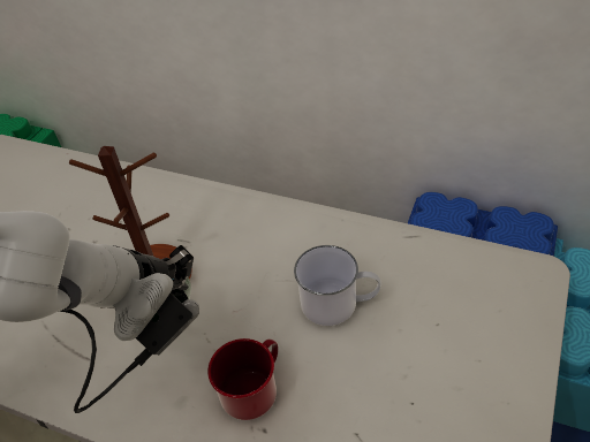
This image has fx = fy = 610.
Q1. Has the red mug at column 250, row 389 got more than 2.2 m of space between it and the camera? (Y/N)
A1. N.

Q2. Need the farther of the surface at column 232, row 101 and the brown wooden mug tree at column 118, row 189 from the camera. Tell me briefly.
A2. The surface at column 232, row 101, I'd say.

Q3. depth from camera for the white mug at column 324, row 276
Tell me briefly.
A3. Roughly 1.11 m.

Q4. How far are the brown wooden mug tree at column 118, row 189 and the white mug at column 324, row 276 from each other? Answer in a sentence.
A4. I'd say 0.39 m.

Q5. Depth of the surface at column 377, row 168 from the viewer? Tell me briefly.
A5. Somewhere near 1.37 m.

